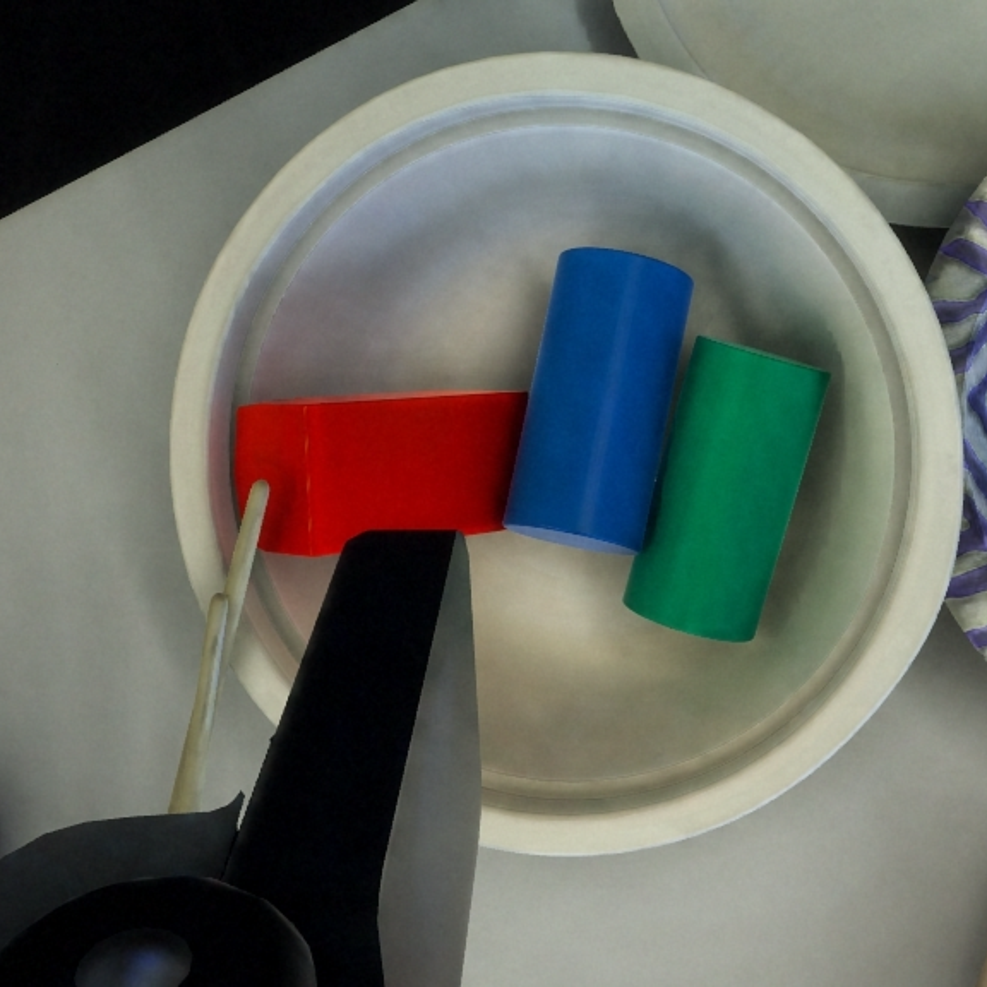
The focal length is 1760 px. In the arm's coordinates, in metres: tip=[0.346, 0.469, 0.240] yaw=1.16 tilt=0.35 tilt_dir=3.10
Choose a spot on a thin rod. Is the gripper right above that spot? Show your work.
Thin rod: pixel (233, 578)
Going straight down, the gripper lands at: (839, 418)
Error right in the picture ≈ -0.114 m
Error up in the picture ≈ -0.028 m
Picture right, in the arm's axes = (cos(yaw), sin(yaw)) = (cos(1.16), sin(1.16)) = (0.399, 0.917)
Picture up, in the arm's axes = (-sin(yaw), cos(yaw)) = (-0.917, 0.399)
Move = error right · picture right + error up · picture up = -0.114 · (0.399, 0.917) + (-0.028) · (-0.917, 0.399) = (-0.020, -0.116) m
New position = tip + move = (0.346, 0.469) + (-0.020, -0.116) = (0.326, 0.353) m
Distance to move = √((-0.020)² + (-0.116)²) = 0.118 m
Lined up (within 0.02 m)? 0.118 ≥ 0.02, so no
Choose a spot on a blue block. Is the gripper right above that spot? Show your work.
Blue block: pixel (592, 453)
Going straight down, the gripper lands at: (839, 418)
Error right in the picture ≈ -0.049 m
Error up in the picture ≈ -0.006 m
Picture right, in the arm's axes = (cos(yaw), sin(yaw)) = (cos(1.16), sin(1.16)) = (0.399, 0.917)
Picture up, in the arm's axes = (-sin(yaw), cos(yaw)) = (-0.917, 0.399)
Move = error right · picture right + error up · picture up = -0.049 · (0.399, 0.917) + (-0.006) · (-0.917, 0.399) = (-0.014, -0.047) m
New position = tip + move = (0.346, 0.469) + (-0.014, -0.047) = (0.332, 0.422) m
Distance to move = √((-0.014)² + (-0.047)²) = 0.049 m
Lined up (within 0.02 m)? 0.049 ≥ 0.02, so no
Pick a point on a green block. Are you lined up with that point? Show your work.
Green block: pixel (732, 432)
Going straight down, the gripper lands at: (839, 418)
Error right in the picture ≈ -0.021 m
Error up in the picture ≈ -0.002 m
Picture right, in the arm's axes = (cos(yaw), sin(yaw)) = (cos(1.16), sin(1.16)) = (0.399, 0.917)
Picture up, in the arm's axes = (-sin(yaw), cos(yaw)) = (-0.917, 0.399)
Move = error right · picture right + error up · picture up = -0.021 · (0.399, 0.917) + (-0.002) · (-0.917, 0.399) = (-0.007, -0.020) m
New position = tip + move = (0.346, 0.469) + (-0.007, -0.020) = (0.339, 0.449) m
Distance to move = √((-0.007)² + (-0.020)²) = 0.021 m
Lined up (within 0.02 m)? 0.021 ≥ 0.02, so no
